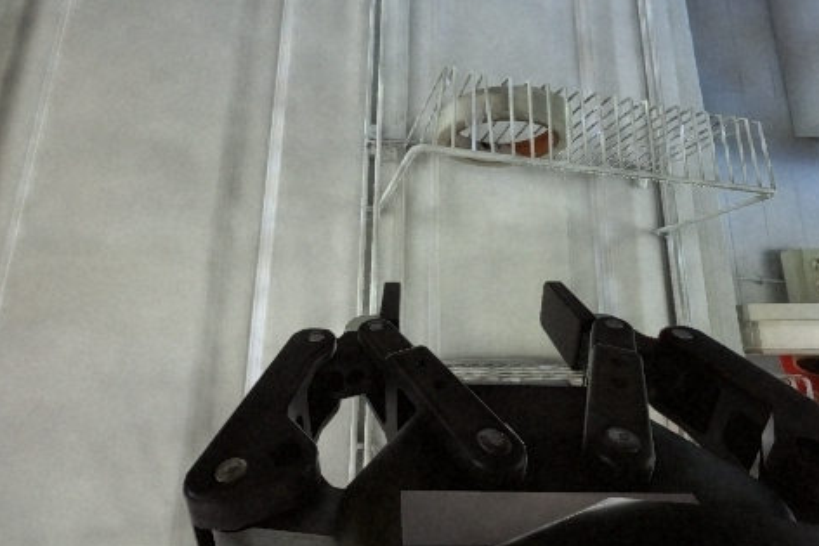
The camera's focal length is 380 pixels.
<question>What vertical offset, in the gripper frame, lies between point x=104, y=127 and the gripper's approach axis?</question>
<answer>Approximately 7.0 centimetres up.</answer>
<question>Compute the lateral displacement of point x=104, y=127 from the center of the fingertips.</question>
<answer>Maybe 27.0 centimetres left.</answer>
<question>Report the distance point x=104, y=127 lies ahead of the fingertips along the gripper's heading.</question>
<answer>About 17.1 centimetres along the axis.</answer>
